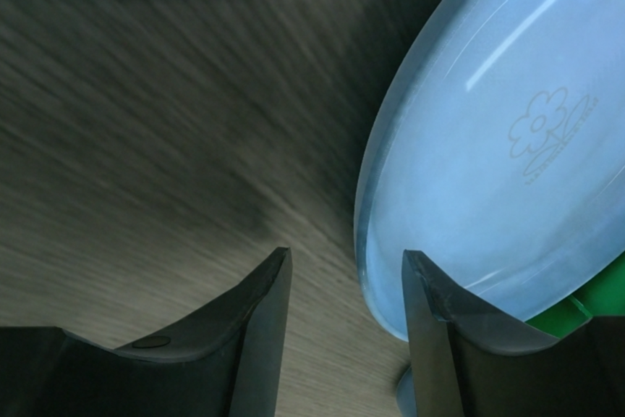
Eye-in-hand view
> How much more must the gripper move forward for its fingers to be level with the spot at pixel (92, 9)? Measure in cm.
0.8
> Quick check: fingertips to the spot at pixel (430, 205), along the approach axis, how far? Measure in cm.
3.3
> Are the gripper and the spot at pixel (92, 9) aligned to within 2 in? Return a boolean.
false
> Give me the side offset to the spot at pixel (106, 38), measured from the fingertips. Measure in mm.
left 51
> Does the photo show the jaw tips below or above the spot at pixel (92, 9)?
below
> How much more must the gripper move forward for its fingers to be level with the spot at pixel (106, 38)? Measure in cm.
0.8
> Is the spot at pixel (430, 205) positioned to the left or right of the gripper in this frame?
right
